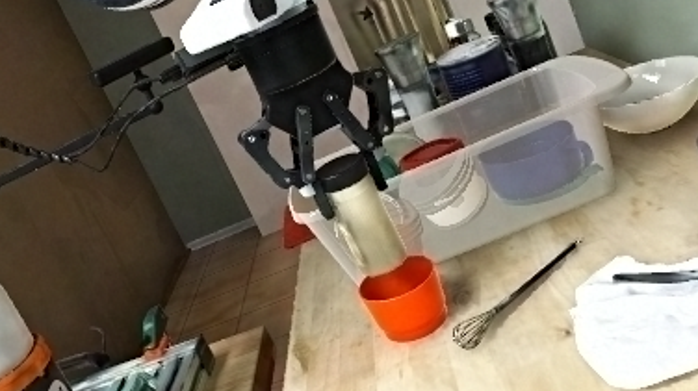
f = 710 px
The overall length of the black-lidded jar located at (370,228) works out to 3.4 inches.
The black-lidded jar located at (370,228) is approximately 1.8 inches in width.
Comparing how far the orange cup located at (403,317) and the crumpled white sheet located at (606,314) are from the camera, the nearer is the crumpled white sheet.
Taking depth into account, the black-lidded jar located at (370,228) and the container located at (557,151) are 8.9 inches apart.
